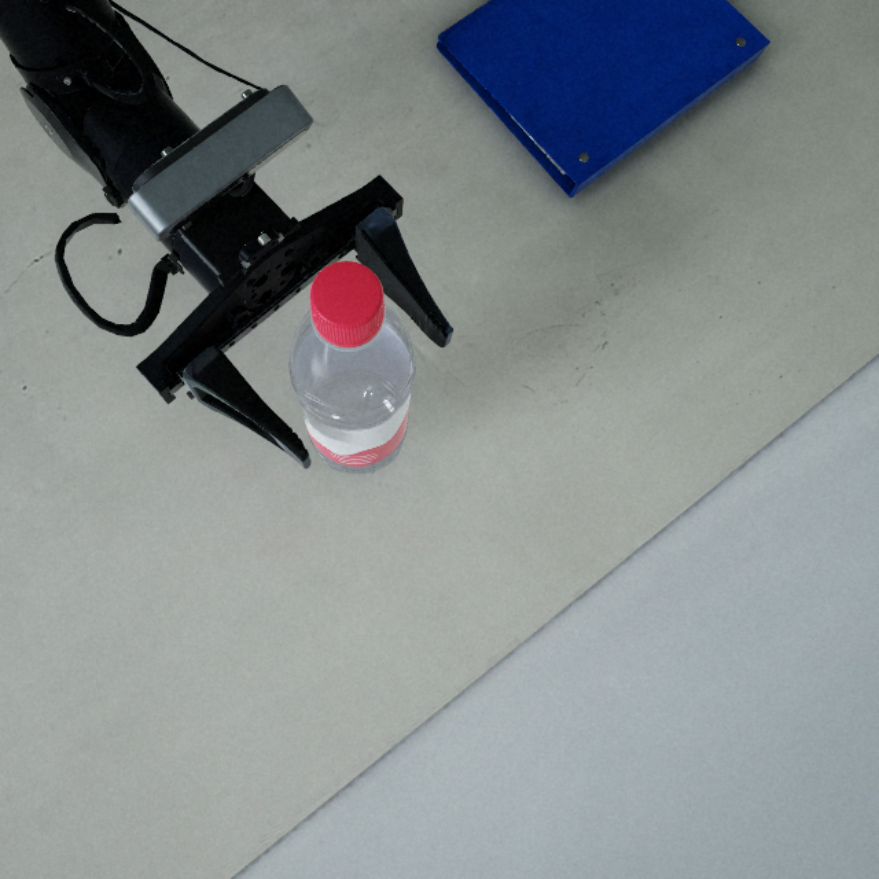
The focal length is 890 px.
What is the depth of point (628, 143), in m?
0.615
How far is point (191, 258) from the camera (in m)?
0.459
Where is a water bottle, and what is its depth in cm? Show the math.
Position in the image: (370, 367)
Edges: (288, 367), (416, 367)
Span in pixels = 416 - 288 = 128 px
True span ≈ 6.1 cm
Depth = focal length · true span / span in pixels = 890 · 6.1 / 128 = 42.4 cm
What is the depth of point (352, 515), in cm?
56.4
